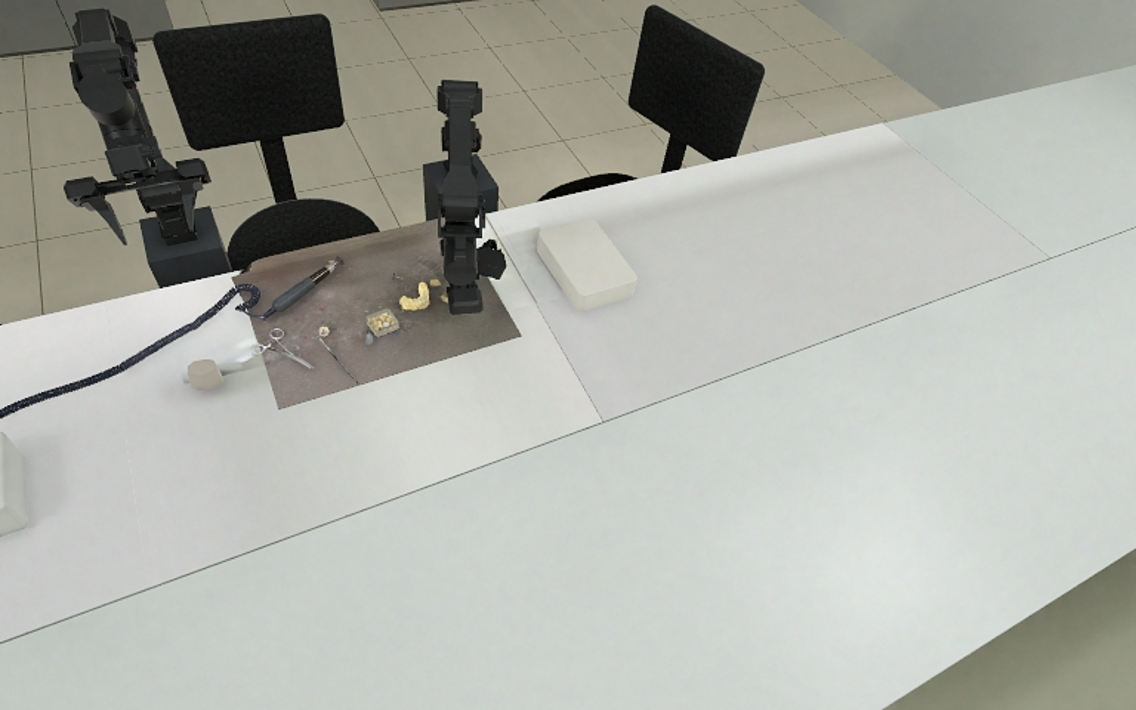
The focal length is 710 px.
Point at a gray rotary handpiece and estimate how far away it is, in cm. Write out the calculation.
Pixel: (301, 292)
Opposite edges: (264, 316), (341, 258)
Span in the image = √((341 - 264)² + (316 - 258)²) = 96 px
Real span ≈ 20.1 cm
Distance from the camera = focal length × real span / span in the image = 710 × 20.1 / 96 = 148.7 cm
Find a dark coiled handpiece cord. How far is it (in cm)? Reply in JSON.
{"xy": [133, 361], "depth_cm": 125.5}
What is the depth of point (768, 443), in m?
1.31
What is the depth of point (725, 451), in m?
1.29
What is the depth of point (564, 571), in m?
1.11
